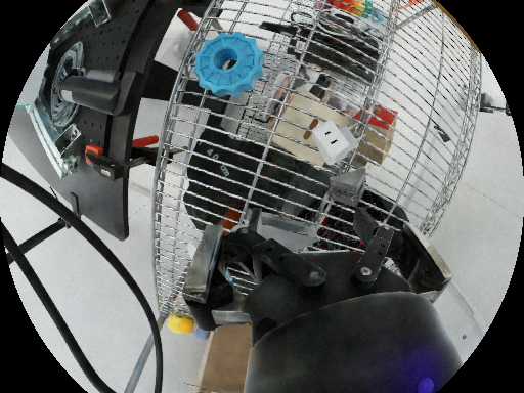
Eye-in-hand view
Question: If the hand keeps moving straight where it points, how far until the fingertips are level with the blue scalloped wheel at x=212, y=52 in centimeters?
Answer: 3.9

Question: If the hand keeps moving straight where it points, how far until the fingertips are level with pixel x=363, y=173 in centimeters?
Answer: 6.0

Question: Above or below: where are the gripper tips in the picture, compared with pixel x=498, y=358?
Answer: above

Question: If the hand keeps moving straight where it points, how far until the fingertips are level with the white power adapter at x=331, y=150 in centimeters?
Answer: 3.6

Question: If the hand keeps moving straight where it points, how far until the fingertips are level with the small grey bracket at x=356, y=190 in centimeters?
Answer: 4.5

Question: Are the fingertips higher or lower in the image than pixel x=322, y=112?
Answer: lower

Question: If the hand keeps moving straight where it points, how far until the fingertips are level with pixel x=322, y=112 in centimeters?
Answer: 28.4

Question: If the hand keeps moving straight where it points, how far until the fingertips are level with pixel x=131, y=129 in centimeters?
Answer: 4.1

